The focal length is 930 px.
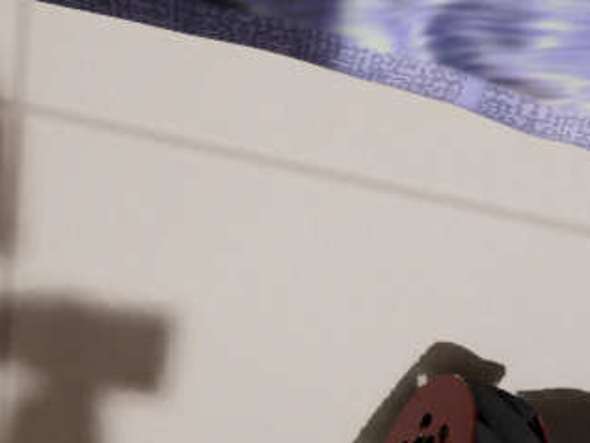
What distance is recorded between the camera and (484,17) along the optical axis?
0.905ft

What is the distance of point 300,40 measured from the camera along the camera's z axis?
0.284m

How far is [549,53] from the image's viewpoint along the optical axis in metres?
0.279

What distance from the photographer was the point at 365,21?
0.278 meters

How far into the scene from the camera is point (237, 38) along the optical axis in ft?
0.929
